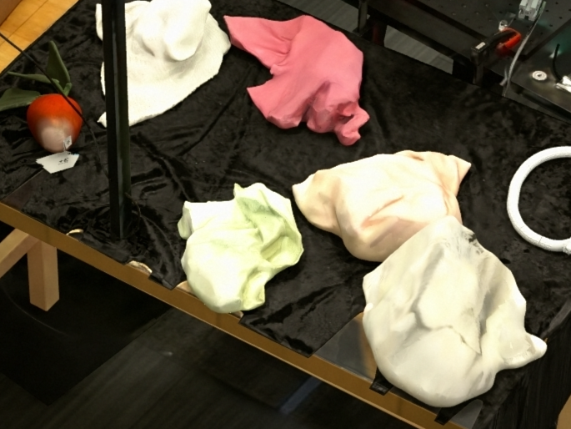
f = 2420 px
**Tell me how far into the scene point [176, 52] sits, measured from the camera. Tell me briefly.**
Estimated at 3.53 meters.

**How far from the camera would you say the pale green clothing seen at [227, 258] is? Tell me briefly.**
It's about 3.26 meters away.

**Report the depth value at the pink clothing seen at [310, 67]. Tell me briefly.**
Looks like 3.54 meters.

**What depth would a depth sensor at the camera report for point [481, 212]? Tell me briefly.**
Roughly 3.41 meters.

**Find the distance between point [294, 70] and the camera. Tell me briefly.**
Somewhere near 3.56 meters.

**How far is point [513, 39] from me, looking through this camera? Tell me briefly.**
3.65 meters from the camera.

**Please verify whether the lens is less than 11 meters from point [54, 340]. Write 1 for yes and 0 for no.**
1

